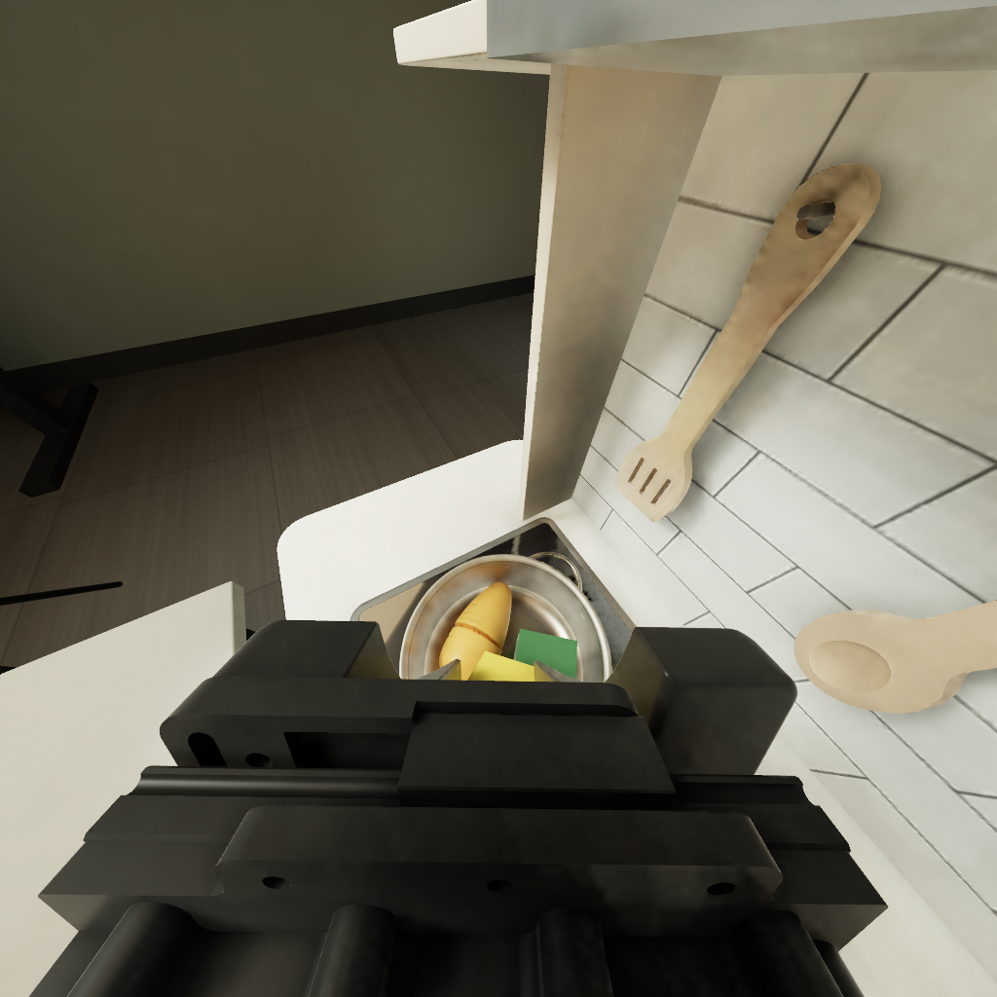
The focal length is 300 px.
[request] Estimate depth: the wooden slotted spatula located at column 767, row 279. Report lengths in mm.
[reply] 103
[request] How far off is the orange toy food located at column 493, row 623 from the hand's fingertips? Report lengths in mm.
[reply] 52
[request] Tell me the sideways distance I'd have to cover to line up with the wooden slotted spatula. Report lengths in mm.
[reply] 94 right
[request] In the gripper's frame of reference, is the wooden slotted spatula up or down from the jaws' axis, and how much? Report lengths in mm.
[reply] 164 up
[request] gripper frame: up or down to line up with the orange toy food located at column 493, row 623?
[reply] down
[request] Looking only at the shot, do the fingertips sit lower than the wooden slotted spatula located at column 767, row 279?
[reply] yes
